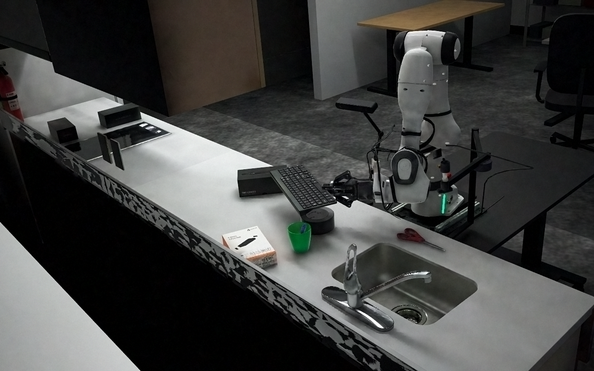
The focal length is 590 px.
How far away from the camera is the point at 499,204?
239.4cm

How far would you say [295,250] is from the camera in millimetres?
1934

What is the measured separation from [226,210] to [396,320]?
0.887 m

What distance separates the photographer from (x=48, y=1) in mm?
2151

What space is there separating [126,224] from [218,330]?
2.134 ft

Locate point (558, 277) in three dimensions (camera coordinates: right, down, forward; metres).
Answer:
(1.314, 0.463, 2.974)

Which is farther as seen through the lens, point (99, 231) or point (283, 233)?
point (99, 231)

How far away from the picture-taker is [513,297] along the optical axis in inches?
64.49

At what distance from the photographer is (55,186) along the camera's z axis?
3.114 meters

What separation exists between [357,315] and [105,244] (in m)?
1.597

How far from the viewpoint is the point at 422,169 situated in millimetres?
1928

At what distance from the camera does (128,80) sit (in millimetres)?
1861

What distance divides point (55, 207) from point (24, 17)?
1176mm

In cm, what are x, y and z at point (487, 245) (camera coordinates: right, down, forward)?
(68.4, 21.4, 212.6)

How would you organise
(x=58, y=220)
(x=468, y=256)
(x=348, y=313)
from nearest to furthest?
(x=348, y=313) → (x=468, y=256) → (x=58, y=220)

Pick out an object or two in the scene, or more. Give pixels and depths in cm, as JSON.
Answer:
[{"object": "faucet", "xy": [352, 303], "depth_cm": 161.3}, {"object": "red scissors", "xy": [418, 238], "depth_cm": 193.9}, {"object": "long dark box", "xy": [112, 117], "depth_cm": 322.8}, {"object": "small dark box", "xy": [62, 133], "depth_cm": 306.2}, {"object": "black keyboard", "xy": [301, 187], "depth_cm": 205.3}]

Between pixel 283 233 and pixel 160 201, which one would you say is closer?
pixel 283 233

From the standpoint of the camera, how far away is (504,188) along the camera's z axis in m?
2.514
